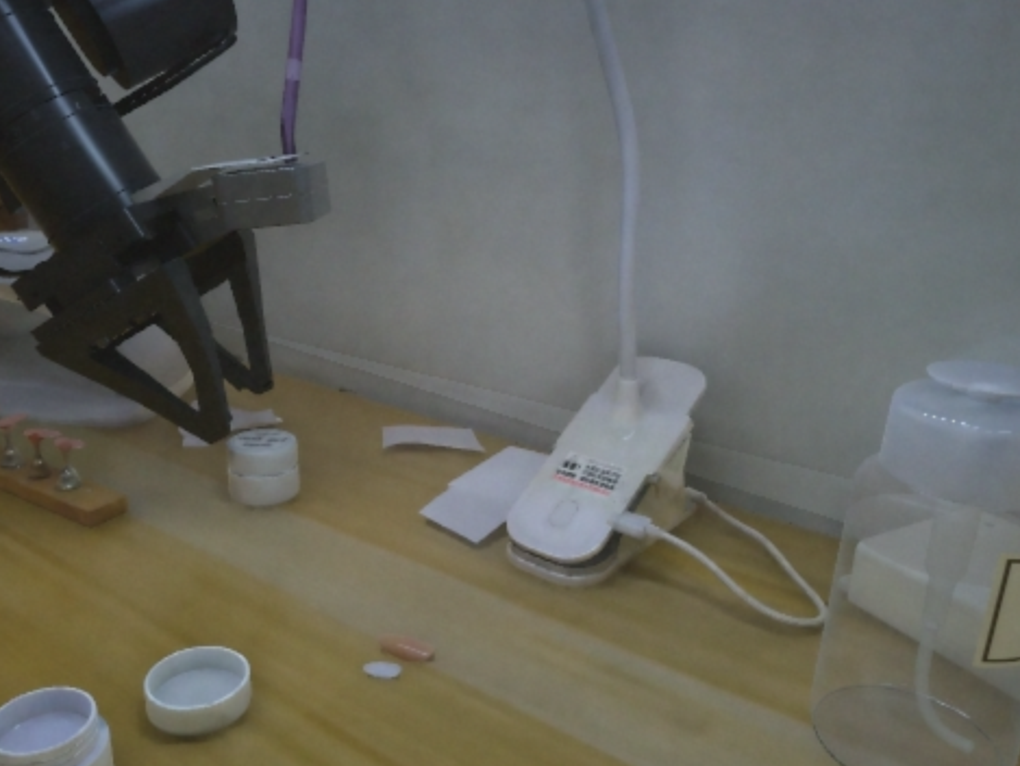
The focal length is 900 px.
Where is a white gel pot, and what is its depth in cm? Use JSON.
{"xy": [266, 460], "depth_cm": 42.7}
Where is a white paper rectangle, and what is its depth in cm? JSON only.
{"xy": [451, 436], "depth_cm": 51.5}
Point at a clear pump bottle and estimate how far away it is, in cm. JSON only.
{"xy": [929, 614], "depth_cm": 24.3}
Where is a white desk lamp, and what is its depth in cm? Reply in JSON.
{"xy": [623, 436], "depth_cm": 40.1}
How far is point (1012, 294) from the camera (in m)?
0.356
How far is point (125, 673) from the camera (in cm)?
31.2
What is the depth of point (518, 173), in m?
0.481
